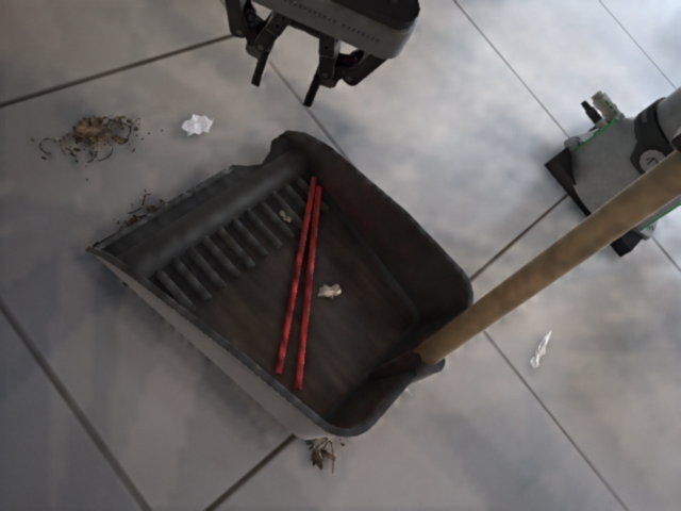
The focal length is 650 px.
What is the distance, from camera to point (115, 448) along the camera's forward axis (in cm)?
51.2

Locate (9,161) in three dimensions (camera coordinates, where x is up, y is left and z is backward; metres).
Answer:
(0.083, 0.294, -0.577)

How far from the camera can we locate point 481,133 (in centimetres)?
90.9

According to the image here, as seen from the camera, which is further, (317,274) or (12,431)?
(317,274)

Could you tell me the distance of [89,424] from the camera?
51.2 centimetres

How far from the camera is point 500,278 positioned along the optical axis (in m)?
0.797

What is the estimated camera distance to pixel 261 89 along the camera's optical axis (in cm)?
75.5

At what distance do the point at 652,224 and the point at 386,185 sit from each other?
1.462ft

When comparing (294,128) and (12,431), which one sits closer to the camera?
(12,431)

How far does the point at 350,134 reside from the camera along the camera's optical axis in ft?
2.589

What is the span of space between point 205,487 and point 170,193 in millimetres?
278

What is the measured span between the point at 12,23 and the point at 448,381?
0.570m

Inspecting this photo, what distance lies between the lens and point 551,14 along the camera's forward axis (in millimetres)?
1158

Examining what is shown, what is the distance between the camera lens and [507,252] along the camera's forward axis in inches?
32.39

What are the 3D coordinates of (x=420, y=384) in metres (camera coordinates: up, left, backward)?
(-0.133, -0.083, -0.672)

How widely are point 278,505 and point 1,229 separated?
1.079 ft

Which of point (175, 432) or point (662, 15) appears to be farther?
point (662, 15)
